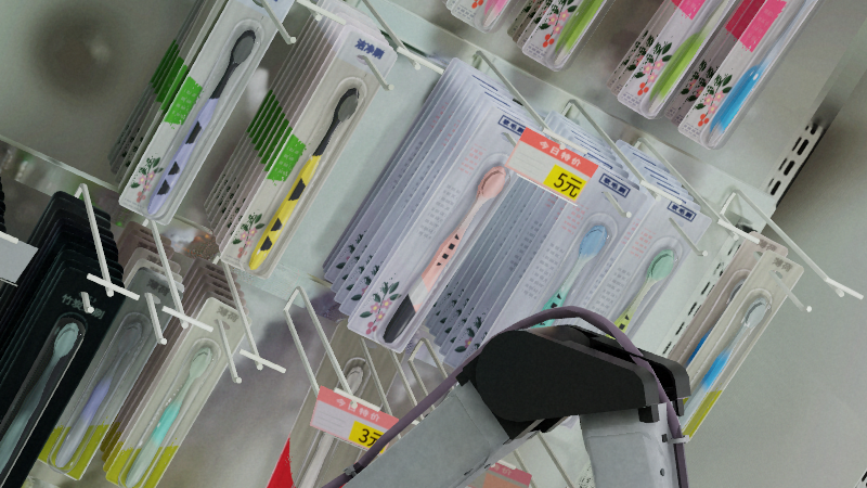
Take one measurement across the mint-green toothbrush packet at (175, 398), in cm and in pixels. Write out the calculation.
Real size ≈ 4.3 cm
Opposite edges: (156, 387), (199, 412)
Apparent size = √((199 − 156)² + (412 − 387)²) = 50 px
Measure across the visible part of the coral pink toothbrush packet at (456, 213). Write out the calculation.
Real size ≈ 23.0 cm
Opposite edges: (373, 341), (519, 119)
Apparent size = √((519 − 373)² + (341 − 119)²) = 266 px
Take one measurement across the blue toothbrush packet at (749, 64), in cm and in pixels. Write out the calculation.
Real size ≈ 4.4 cm
Opposite edges: (730, 51), (770, 79)
Apparent size = √((770 − 730)² + (79 − 51)²) = 49 px
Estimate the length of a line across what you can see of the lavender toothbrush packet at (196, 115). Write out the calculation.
Real size ≈ 20.2 cm
Opposite edges: (142, 215), (258, 5)
Apparent size = √((258 − 142)² + (215 − 5)²) = 240 px
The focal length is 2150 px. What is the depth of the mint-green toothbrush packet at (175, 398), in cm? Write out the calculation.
Depth = focal length × real size ÷ apparent size = 2150 × 4.3 ÷ 50 = 184.9 cm
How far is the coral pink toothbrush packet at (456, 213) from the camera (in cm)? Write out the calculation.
Depth = focal length × real size ÷ apparent size = 2150 × 23.0 ÷ 266 = 185.9 cm
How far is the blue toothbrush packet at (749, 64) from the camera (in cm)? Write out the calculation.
Depth = focal length × real size ÷ apparent size = 2150 × 4.4 ÷ 49 = 193.1 cm
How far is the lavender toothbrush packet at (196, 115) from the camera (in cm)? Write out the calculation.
Depth = focal length × real size ÷ apparent size = 2150 × 20.2 ÷ 240 = 181.0 cm
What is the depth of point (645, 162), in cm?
197.1
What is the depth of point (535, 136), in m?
1.696
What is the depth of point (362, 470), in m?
1.564
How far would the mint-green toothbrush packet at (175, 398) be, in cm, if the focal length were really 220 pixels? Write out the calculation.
Depth = focal length × real size ÷ apparent size = 220 × 4.3 ÷ 50 = 18.9 cm
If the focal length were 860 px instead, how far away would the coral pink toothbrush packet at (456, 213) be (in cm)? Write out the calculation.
Depth = focal length × real size ÷ apparent size = 860 × 23.0 ÷ 266 = 74.4 cm
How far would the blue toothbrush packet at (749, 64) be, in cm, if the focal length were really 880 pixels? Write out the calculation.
Depth = focal length × real size ÷ apparent size = 880 × 4.4 ÷ 49 = 79.0 cm
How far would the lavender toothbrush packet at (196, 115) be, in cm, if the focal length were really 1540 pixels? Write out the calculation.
Depth = focal length × real size ÷ apparent size = 1540 × 20.2 ÷ 240 = 129.6 cm
